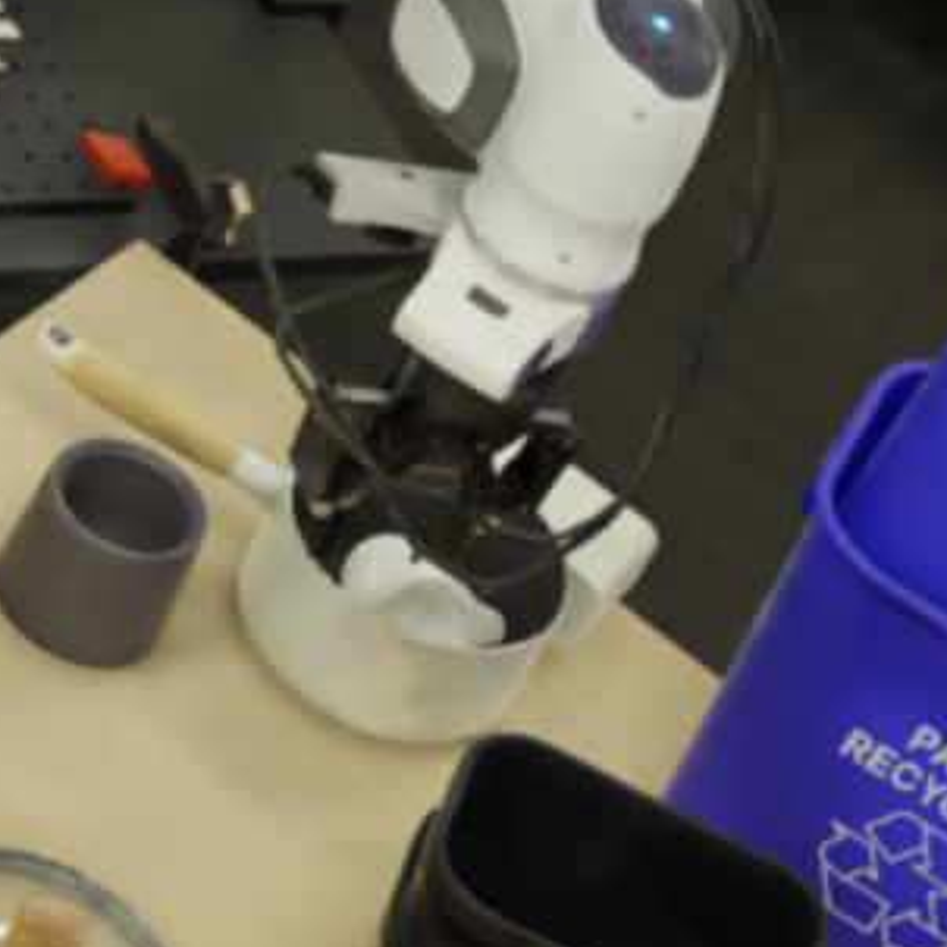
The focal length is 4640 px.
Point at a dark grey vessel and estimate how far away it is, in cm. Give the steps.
Pixel: (136, 550)
Edge pixels: (51, 655), (153, 450)
Apparent size = sqrt((153 - 51)**2 + (655 - 450)**2) = 229 px
Real size ~ 12.0 cm
Distance from the camera = focal length * real size / apparent size = 4640 * 12.0 / 229 = 243.1 cm
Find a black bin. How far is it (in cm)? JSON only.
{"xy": [725, 936], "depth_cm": 221.3}
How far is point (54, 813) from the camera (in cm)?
231.2
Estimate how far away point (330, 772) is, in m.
2.422
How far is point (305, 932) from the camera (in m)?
2.331
